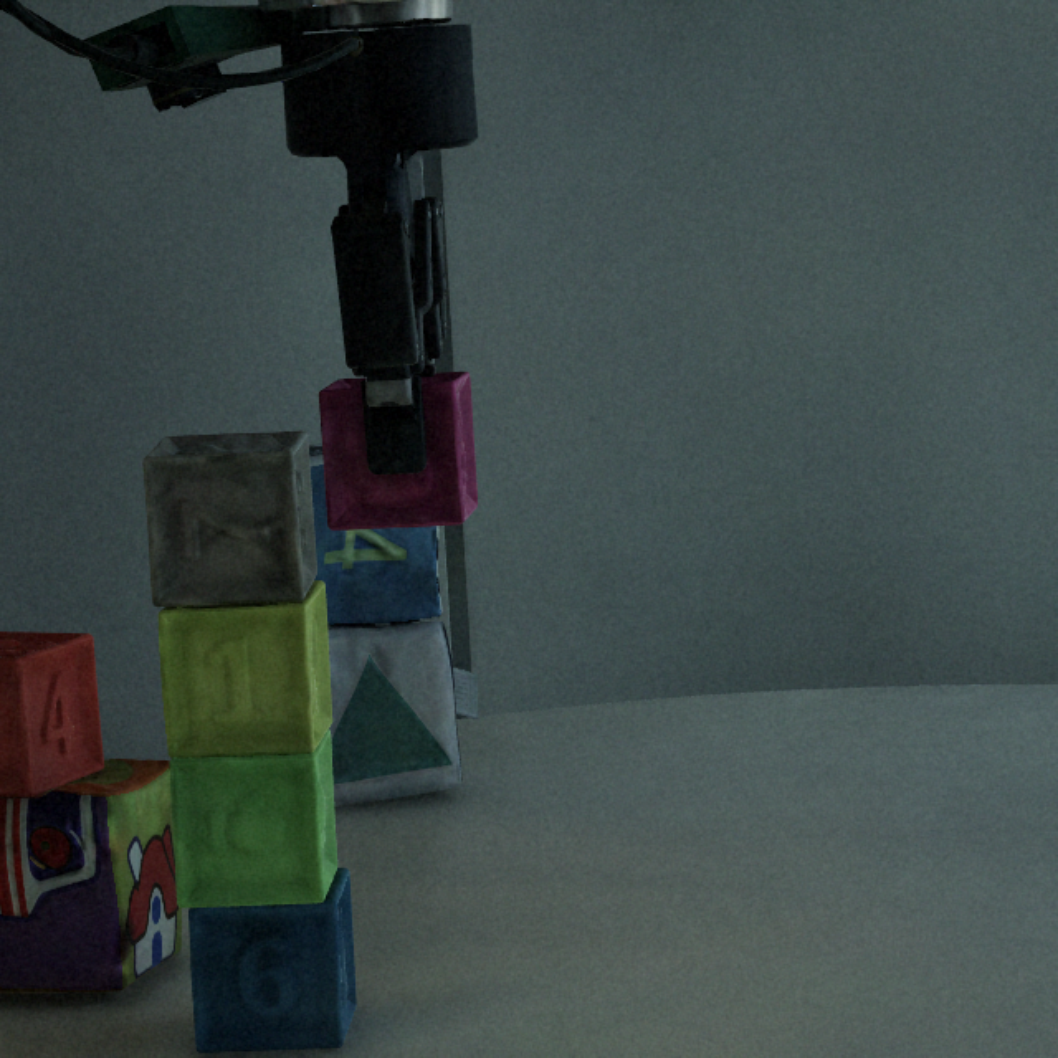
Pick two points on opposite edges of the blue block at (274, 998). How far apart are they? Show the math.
Real size ≈ 5.4 cm
Opposite edges: (269, 904), (277, 1049)
Apparent size = sqrt((277 - 269)^2 + (1049 - 904)^2) = 145 px
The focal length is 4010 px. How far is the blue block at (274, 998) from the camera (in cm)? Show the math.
Distance from the camera = focal length * real size / apparent size = 4010 * 5.4 / 145 = 149.3 cm
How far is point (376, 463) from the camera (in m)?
1.56
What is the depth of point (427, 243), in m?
1.55
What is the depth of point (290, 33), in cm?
157.5
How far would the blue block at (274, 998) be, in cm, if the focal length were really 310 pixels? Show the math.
Distance from the camera = focal length * real size / apparent size = 310 * 5.4 / 145 = 11.5 cm
